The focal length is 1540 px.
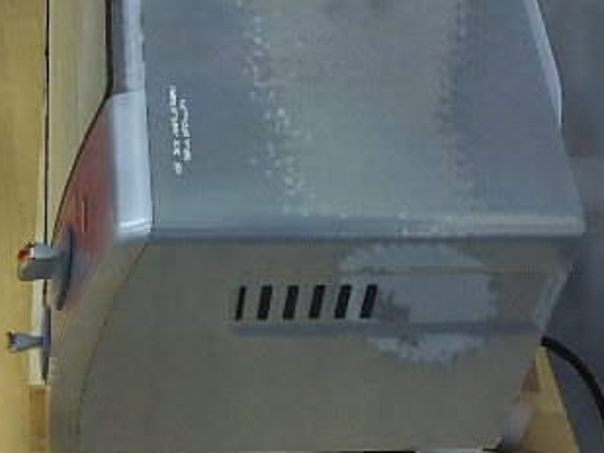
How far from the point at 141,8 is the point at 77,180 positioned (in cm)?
8.2

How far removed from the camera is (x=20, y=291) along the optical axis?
2.891ft

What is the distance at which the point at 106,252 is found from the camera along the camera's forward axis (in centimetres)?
61.7

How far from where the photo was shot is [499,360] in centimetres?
70.4

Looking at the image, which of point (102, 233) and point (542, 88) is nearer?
point (102, 233)

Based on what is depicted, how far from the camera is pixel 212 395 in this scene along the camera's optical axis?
2.308ft

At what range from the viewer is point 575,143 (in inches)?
52.53

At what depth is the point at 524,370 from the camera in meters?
0.71

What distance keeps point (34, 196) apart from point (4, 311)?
87 millimetres

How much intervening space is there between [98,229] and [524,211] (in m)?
0.17

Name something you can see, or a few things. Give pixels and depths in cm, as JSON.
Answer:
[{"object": "silver toaster oven", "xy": [294, 202], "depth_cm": 62.5}]

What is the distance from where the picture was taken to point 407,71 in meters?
0.68

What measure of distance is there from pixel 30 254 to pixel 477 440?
0.796 feet

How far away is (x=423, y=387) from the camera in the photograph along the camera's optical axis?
2.349ft

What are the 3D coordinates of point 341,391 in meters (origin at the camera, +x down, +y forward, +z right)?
(0.076, 0.712, 0.018)

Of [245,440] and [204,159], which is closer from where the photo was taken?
[204,159]

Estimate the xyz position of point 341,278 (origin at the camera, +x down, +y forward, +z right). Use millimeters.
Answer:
(22, 647, 16)

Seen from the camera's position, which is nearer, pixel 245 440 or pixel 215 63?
pixel 215 63
